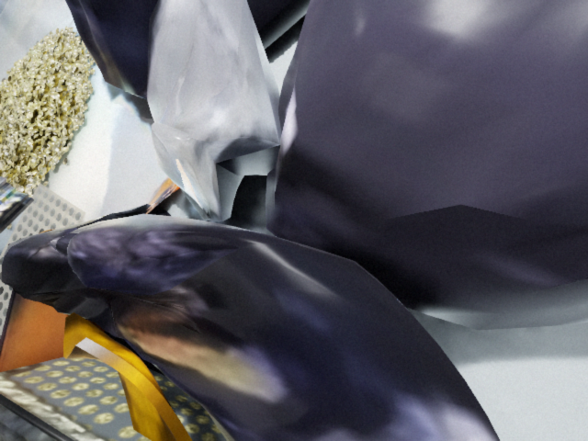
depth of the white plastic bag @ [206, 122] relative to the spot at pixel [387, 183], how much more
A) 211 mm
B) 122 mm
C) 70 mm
B
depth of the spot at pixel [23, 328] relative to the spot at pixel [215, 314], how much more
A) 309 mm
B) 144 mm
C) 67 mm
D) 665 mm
B
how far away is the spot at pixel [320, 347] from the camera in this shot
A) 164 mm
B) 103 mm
B
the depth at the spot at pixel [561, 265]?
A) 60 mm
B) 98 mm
B
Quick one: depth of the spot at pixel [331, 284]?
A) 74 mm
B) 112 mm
B
